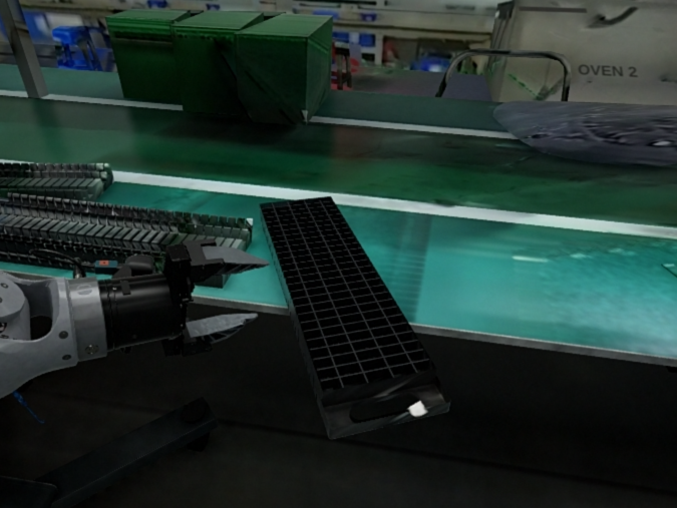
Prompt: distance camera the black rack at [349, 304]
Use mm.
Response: 588 mm.

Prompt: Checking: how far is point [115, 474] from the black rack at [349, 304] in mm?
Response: 824 mm.

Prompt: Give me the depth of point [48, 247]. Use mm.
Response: 669 mm.

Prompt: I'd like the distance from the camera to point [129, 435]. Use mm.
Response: 1140 mm.

